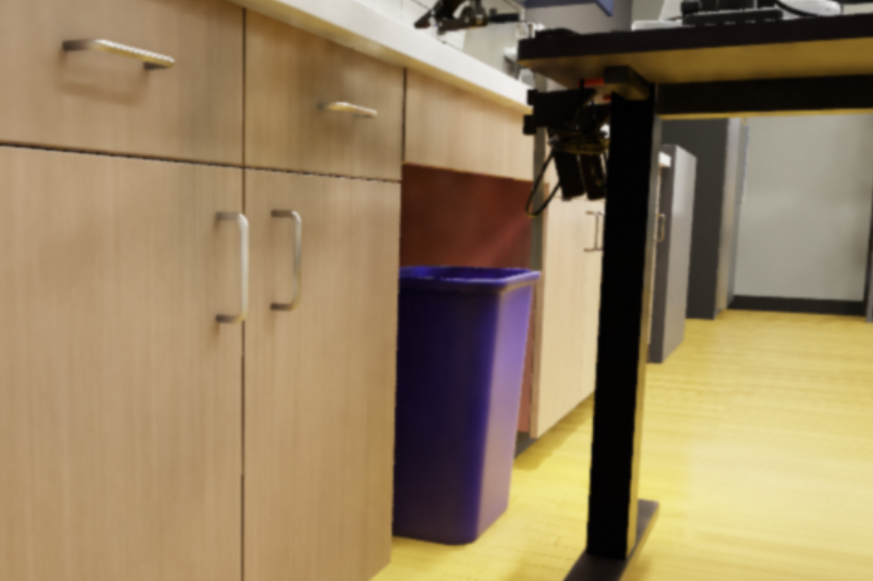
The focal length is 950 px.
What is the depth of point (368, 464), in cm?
132.6
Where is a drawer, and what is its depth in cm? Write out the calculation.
Position in the image: (334, 119)
Endpoints: (319, 174), (323, 37)
Apparent span = √((323 - 319)² + (174 - 37)²) = 137 px
Real span ≈ 15.7 cm
Depth = focal length × real span / apparent span = 950 × 15.7 / 137 = 108.9 cm
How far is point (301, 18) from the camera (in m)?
1.025
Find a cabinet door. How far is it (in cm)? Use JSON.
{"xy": [554, 283], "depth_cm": 229.2}
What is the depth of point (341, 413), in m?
1.232
